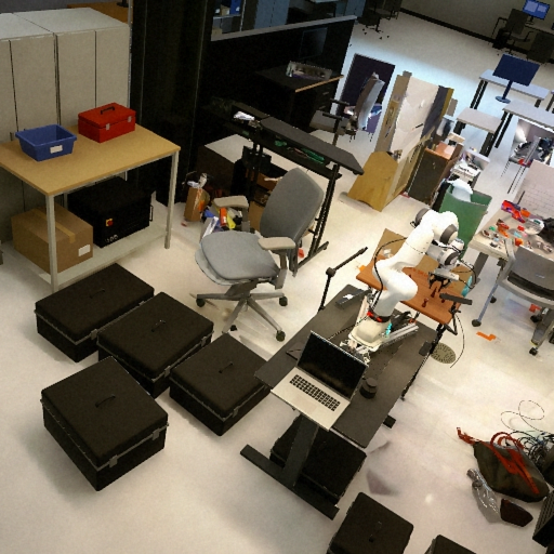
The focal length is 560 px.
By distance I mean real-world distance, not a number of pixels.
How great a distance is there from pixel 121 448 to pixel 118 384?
0.370 m

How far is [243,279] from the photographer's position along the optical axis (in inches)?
138.16

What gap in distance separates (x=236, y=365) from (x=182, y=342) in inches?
13.68

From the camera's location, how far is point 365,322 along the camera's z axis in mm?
2833

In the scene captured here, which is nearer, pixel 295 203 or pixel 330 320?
pixel 330 320

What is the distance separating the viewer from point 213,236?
12.272 ft

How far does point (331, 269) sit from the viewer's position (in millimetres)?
2977

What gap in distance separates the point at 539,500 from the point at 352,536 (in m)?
1.301

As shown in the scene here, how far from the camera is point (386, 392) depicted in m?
2.675

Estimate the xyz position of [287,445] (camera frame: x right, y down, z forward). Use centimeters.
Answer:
(5.6, 92.1, 305.6)

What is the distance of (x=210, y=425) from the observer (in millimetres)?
3161

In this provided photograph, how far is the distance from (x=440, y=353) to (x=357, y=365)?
183.7 centimetres

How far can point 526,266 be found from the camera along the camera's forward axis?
414.5 centimetres

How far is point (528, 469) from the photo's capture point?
323.5cm

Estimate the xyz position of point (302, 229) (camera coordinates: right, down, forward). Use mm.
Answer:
(158, -292, 3467)

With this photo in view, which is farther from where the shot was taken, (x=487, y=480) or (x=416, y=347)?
(x=487, y=480)

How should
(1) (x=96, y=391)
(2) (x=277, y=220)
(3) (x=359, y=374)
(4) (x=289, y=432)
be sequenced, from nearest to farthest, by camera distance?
1. (3) (x=359, y=374)
2. (1) (x=96, y=391)
3. (4) (x=289, y=432)
4. (2) (x=277, y=220)
